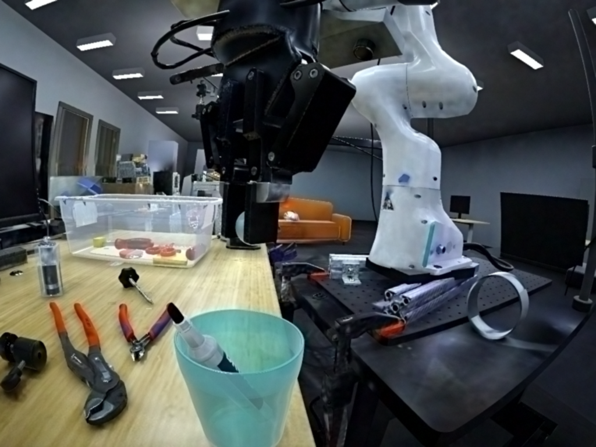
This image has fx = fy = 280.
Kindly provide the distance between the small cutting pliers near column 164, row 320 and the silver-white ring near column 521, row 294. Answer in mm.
approximately 460 mm

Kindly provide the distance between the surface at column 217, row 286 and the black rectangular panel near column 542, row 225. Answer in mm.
approximately 968 mm

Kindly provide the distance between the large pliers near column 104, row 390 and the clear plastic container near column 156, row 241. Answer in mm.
approximately 400 mm

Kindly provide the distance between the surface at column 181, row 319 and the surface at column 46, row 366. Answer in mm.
approximately 207 mm

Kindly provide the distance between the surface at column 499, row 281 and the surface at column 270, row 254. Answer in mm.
approximately 717 mm

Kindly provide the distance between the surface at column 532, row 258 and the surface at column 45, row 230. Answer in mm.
approximately 2026 mm

